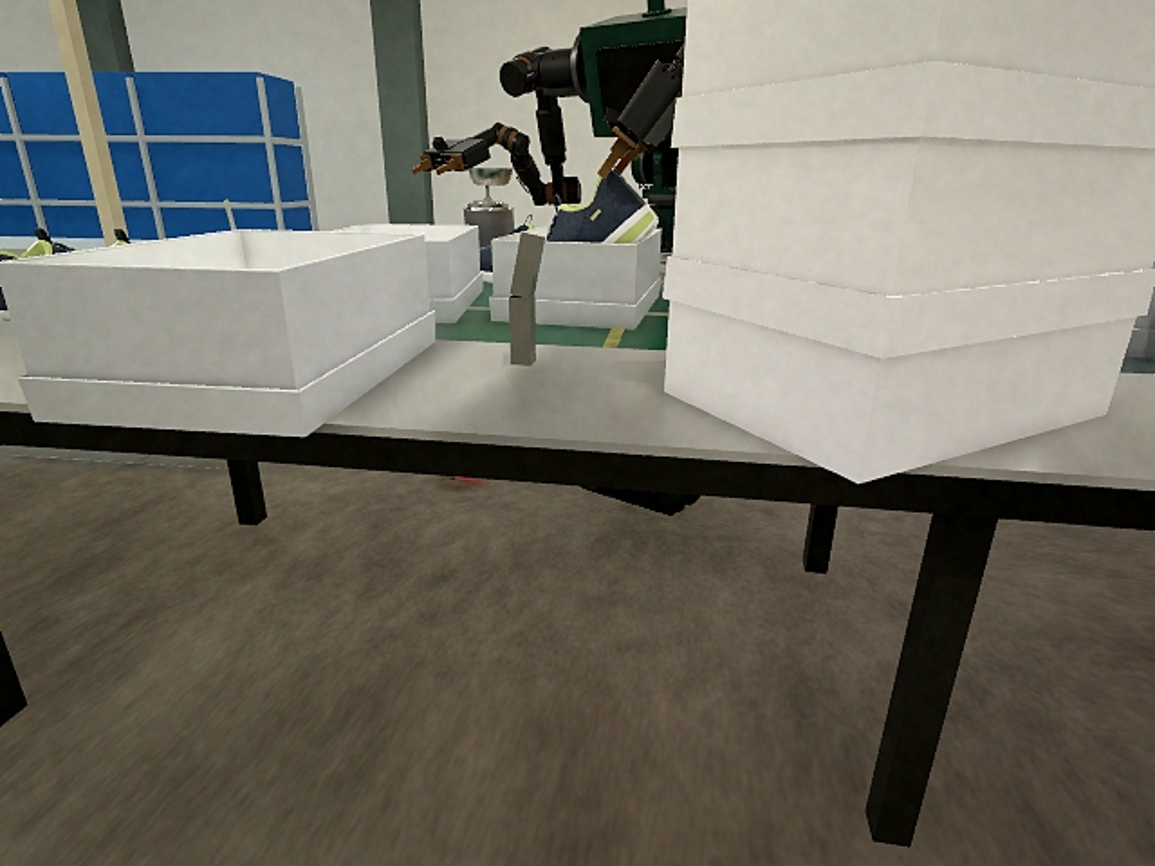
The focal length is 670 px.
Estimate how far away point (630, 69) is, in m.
1.537
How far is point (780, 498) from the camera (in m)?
0.755
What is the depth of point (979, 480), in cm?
71.3
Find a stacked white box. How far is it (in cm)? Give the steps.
Pixel: (995, 217)
Endpoints: (914, 137), (914, 294)
Apparent span = 294 - 137 = 157 px
Actual span ~ 8.8 cm
Distance from the camera = focal length * actual span / apparent span = 670 * 8.8 / 157 = 37.6 cm
